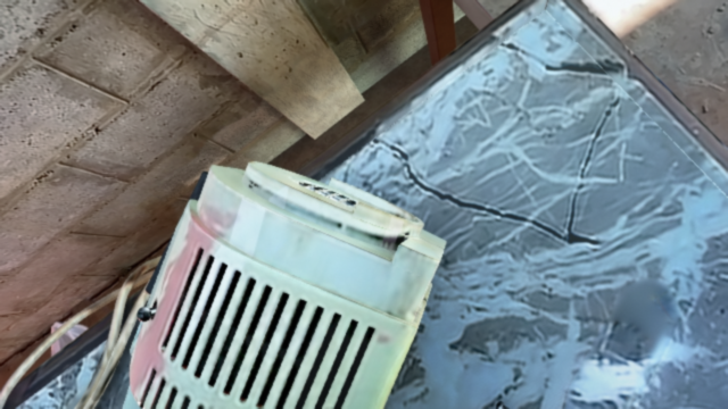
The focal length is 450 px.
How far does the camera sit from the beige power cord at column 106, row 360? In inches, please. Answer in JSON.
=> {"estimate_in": 10.0}
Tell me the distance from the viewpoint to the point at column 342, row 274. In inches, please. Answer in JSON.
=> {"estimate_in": 5.2}
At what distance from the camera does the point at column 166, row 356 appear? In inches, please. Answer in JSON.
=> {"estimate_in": 5.6}
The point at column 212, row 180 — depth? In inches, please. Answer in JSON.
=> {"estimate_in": 6.1}
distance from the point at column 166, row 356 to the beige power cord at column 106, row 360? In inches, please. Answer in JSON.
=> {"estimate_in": 5.8}
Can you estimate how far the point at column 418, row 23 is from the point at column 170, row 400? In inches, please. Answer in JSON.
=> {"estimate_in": 47.5}
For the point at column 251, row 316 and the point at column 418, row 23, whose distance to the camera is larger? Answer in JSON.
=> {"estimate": "point at column 418, row 23"}
